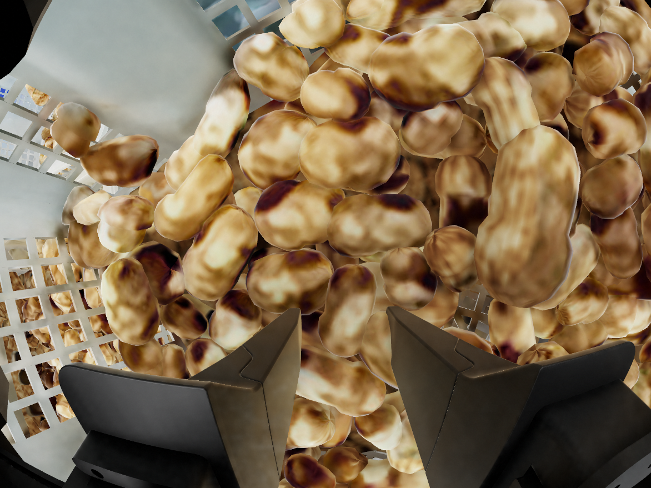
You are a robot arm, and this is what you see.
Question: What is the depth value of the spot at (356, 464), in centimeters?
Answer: Somewhere near 12.4 centimeters.

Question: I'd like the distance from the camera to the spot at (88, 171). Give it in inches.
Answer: Depth: 4.1 inches.

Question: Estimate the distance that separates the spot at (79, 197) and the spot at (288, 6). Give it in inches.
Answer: It comes to 4.8 inches.

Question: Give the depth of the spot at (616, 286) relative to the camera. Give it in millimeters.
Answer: 95 millimeters or so.

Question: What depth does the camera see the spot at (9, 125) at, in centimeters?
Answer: The depth is 37.3 centimeters.

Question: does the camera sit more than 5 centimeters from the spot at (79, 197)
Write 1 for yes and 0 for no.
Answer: 1

